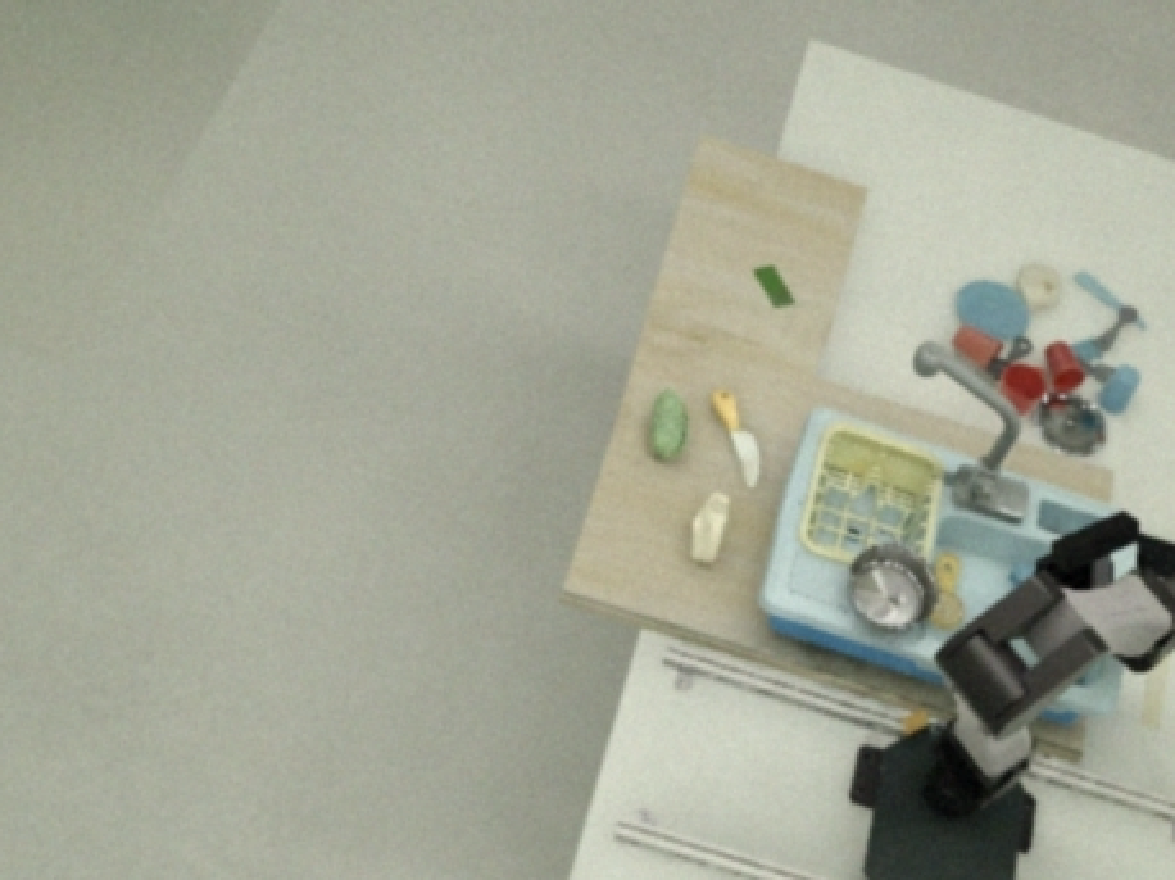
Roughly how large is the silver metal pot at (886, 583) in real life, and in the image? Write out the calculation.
Actual size ≈ 9.9 cm
Edge pixels: (849, 567), (933, 609)
Apparent size = √((933 − 849)² + (609 − 567)²) = 94 px
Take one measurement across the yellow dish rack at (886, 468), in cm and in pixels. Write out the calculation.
Actual size ≈ 14.5 cm
Edge pixels: (808, 484), (935, 514)
Apparent size = √((935 − 808)² + (514 − 484)²) = 130 px
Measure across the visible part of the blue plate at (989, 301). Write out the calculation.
Actual size ≈ 9.9 cm
Edge pixels: (959, 291), (1028, 326)
Apparent size = √((1028 − 959)² + (326 − 291)²) = 77 px
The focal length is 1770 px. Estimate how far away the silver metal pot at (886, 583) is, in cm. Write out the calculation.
Depth = focal length × actual size ÷ apparent size = 1770 × 9.9 ÷ 94 = 186.4 cm
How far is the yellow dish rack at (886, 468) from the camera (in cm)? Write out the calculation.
Depth = focal length × actual size ÷ apparent size = 1770 × 14.5 ÷ 130 = 197.4 cm
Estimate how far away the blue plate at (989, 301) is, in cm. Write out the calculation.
Depth = focal length × actual size ÷ apparent size = 1770 × 9.9 ÷ 77 = 227.6 cm
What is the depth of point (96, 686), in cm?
249.2
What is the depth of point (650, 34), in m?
3.52
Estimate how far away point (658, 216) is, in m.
3.25
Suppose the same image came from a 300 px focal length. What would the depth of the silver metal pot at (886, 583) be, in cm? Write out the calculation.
Depth = focal length × actual size ÷ apparent size = 300 × 9.9 ÷ 94 = 31.6 cm
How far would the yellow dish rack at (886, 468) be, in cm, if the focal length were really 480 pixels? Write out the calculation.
Depth = focal length × actual size ÷ apparent size = 480 × 14.5 ÷ 130 = 53.5 cm
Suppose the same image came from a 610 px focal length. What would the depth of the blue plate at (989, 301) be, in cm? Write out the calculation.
Depth = focal length × actual size ÷ apparent size = 610 × 9.9 ÷ 77 = 78.4 cm
